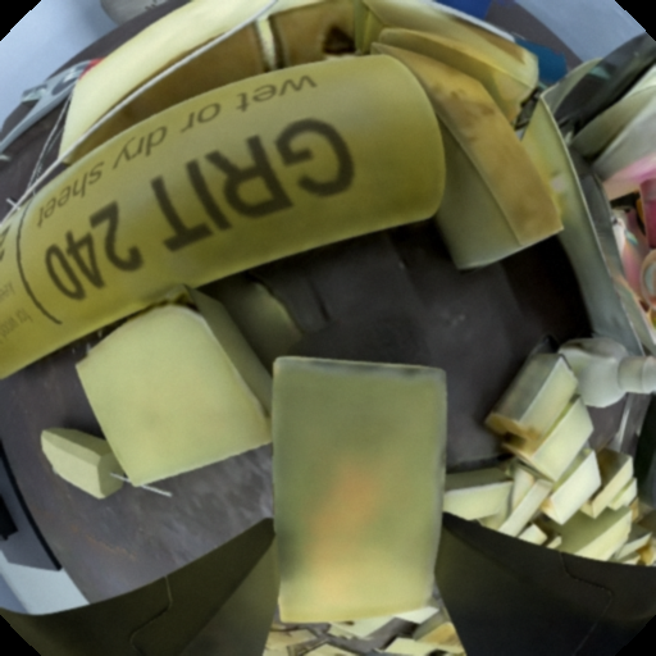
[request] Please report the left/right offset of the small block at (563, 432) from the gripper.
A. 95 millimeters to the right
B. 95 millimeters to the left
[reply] A.
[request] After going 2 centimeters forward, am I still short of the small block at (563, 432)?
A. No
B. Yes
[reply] B.
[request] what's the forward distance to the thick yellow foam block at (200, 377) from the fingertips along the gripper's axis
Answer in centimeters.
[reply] 2.3 centimeters
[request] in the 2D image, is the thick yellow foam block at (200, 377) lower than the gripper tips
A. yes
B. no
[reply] B.
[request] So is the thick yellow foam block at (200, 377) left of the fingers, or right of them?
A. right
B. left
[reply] B.
